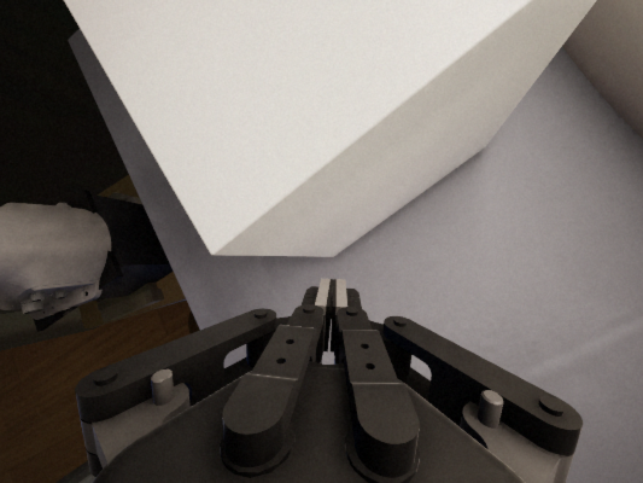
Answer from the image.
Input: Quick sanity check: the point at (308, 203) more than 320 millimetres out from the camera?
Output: No.
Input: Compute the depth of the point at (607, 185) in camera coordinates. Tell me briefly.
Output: It's roughly 293 millimetres from the lens.
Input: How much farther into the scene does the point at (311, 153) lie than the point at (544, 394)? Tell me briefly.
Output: Approximately 52 millimetres.
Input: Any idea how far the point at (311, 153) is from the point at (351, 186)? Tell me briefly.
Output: Best guess: 49 millimetres.
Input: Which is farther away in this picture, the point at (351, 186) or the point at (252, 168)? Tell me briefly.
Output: My answer is the point at (351, 186).
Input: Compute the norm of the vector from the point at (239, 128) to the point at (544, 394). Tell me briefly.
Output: I'd say 149 millimetres.
